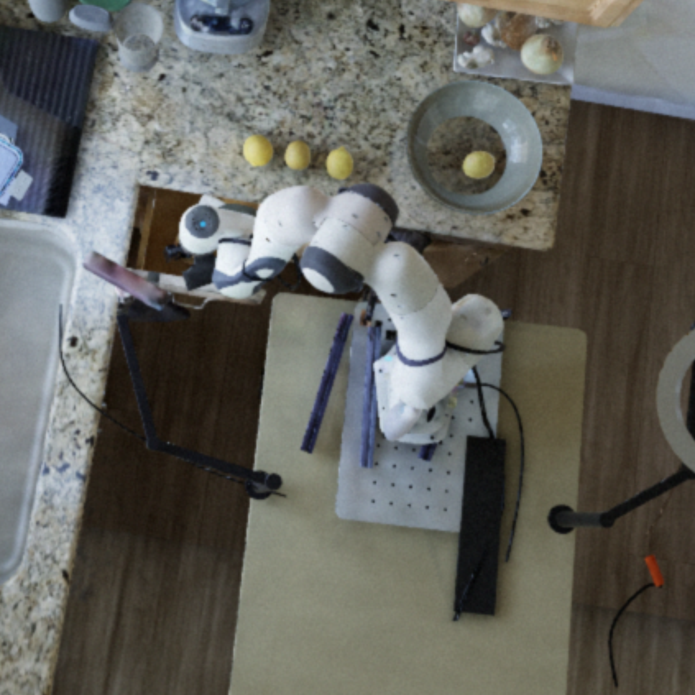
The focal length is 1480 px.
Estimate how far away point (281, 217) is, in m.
2.703
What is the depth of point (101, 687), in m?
3.791
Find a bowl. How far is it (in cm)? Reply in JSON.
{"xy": [457, 107], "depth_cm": 322.2}
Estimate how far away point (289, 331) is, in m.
3.180
